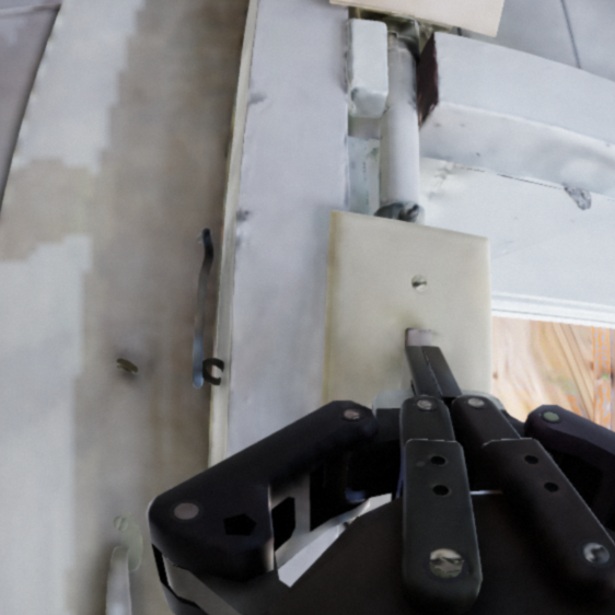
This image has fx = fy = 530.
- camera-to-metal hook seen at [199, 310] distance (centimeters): 20.2
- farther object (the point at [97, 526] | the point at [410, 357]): point at [97, 526]
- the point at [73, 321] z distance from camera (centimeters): 23.9
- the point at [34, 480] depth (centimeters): 21.8
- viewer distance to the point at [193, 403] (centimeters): 24.4
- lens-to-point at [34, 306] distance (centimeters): 23.6
